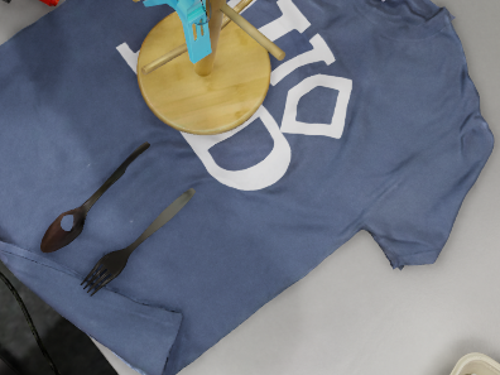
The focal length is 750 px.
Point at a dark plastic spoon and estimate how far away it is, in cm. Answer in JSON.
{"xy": [49, 239], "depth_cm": 88.5}
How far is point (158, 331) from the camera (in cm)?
85.2
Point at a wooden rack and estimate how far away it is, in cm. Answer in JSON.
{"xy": [177, 82], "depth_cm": 91.7}
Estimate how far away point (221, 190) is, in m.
0.904
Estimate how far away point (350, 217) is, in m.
0.898
